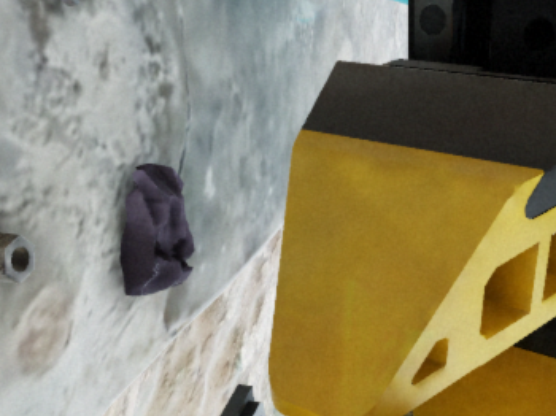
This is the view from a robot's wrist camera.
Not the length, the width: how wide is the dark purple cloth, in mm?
38 millimetres
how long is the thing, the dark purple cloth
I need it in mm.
70 millimetres
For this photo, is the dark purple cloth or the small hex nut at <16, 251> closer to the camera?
the small hex nut
